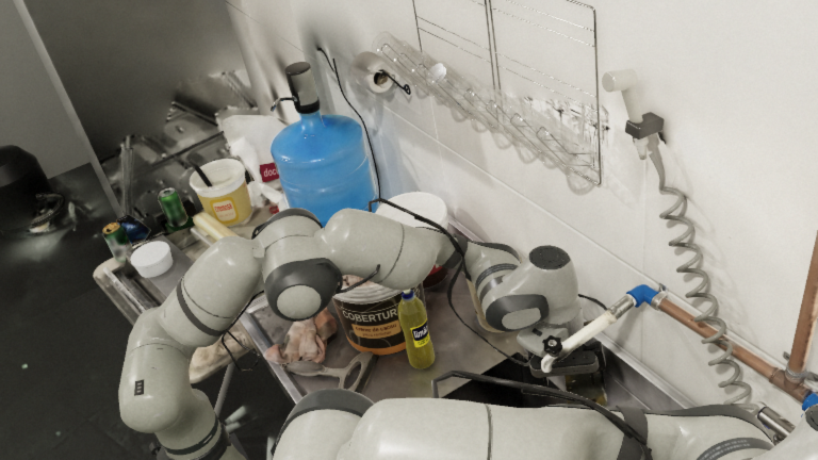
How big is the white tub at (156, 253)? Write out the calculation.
True size ≈ 10.6 cm
Edges: (135, 267), (170, 250)
Apparent size = √((170 - 135)² + (267 - 250)²) = 39 px
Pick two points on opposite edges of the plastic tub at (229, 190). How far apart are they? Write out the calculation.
True size ≈ 15.6 cm
Edges: (198, 195), (246, 186)
Apparent size = √((246 - 198)² + (195 - 186)²) = 49 px
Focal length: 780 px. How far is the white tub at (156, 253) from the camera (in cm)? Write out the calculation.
Depth = focal length · true size / apparent size = 780 · 10.6 / 39 = 212.0 cm
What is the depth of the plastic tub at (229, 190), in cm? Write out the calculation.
Depth = focal length · true size / apparent size = 780 · 15.6 / 49 = 248.3 cm
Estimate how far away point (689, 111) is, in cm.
112.6
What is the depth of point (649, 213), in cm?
131.1
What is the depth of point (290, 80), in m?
2.04
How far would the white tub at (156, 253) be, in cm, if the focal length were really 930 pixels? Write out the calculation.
Depth = focal length · true size / apparent size = 930 · 10.6 / 39 = 252.8 cm
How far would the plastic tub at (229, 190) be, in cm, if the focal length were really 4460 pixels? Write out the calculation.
Depth = focal length · true size / apparent size = 4460 · 15.6 / 49 = 1419.9 cm
